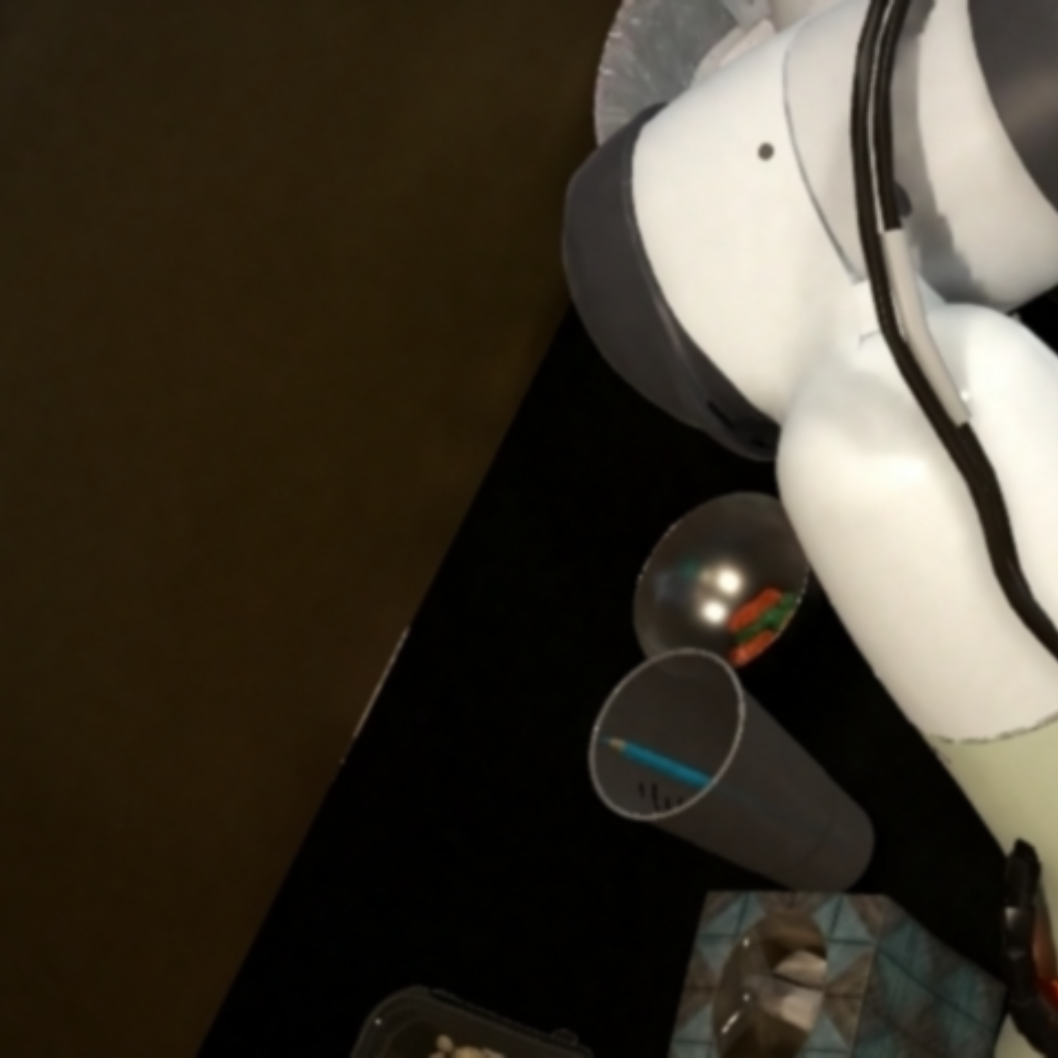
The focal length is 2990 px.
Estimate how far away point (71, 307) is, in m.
1.736
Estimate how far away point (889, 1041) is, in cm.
150.8
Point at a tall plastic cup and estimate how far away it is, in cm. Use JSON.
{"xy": [741, 818], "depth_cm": 158.7}
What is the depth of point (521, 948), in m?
1.799
